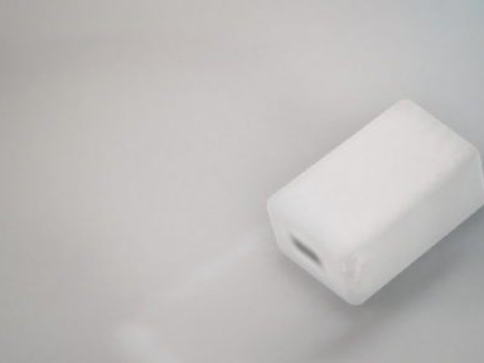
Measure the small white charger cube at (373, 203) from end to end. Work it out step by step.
Real span ≈ 5.8 cm
Edge pixels: (298, 264), (458, 136)
Span in pixels = √((458 - 298)² + (264 - 136)²) = 205 px
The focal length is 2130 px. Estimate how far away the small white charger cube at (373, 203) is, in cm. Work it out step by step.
Distance from the camera = focal length × real span / span in pixels = 2130 × 5.8 / 205 = 60.3 cm
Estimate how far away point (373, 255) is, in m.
0.587
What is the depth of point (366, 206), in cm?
59.0
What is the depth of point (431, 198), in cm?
59.1
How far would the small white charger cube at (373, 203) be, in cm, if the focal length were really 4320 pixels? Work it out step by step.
Distance from the camera = focal length × real span / span in pixels = 4320 × 5.8 / 205 = 122.2 cm
